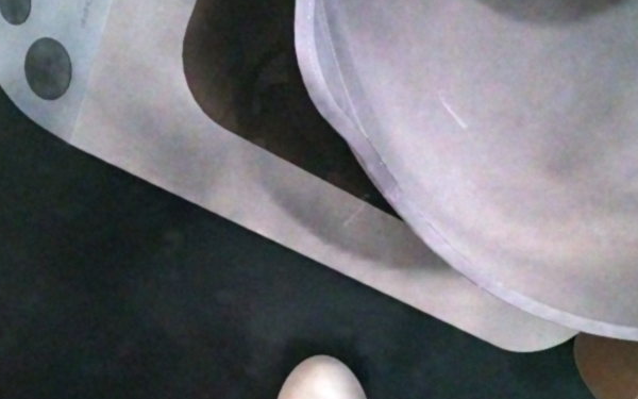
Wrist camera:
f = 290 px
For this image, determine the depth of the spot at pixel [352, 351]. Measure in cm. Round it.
Approximately 12cm.
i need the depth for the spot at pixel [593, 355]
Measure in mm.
Approximately 111mm.
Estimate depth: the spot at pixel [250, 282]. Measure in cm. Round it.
Approximately 11cm.
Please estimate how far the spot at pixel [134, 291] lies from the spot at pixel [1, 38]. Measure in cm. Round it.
Approximately 8cm.
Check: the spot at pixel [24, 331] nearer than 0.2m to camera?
Yes.
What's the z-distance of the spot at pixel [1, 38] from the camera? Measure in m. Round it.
Approximately 0.06m.
